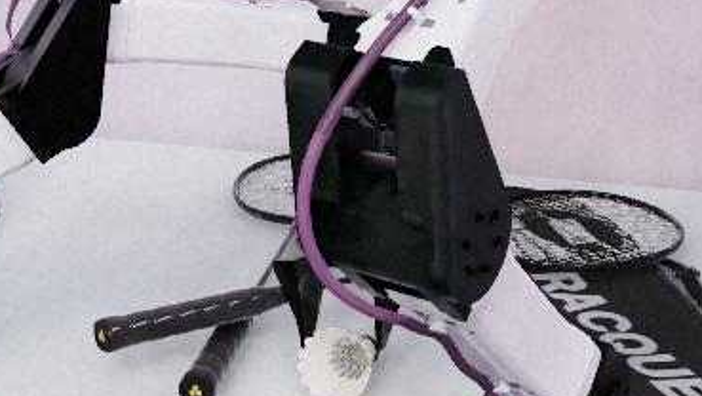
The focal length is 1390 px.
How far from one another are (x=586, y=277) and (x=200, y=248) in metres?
0.405

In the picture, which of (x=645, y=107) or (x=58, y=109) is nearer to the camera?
(x=58, y=109)

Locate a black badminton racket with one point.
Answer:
(227, 311)

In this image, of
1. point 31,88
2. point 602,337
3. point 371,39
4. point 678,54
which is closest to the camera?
point 371,39

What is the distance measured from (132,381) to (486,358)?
476 mm

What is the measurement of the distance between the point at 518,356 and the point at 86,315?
0.621m

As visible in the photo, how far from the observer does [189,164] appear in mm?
1731

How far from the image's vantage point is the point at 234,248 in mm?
1469

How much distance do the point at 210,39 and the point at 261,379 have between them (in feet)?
0.965

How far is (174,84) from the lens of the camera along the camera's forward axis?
1.784 meters

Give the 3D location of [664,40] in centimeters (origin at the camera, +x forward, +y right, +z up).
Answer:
(160.2, 36.4, 18.2)

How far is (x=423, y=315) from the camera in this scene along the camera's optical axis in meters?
0.755

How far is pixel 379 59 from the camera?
66.5 cm

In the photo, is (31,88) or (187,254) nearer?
(31,88)

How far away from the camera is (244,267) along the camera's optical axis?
1420 mm

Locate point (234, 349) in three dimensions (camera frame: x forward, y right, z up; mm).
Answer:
(1201, -100, -130)

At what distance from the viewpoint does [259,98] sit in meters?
1.759

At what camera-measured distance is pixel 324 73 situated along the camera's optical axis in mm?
663

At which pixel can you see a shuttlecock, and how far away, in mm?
(364, 351), 1200 mm
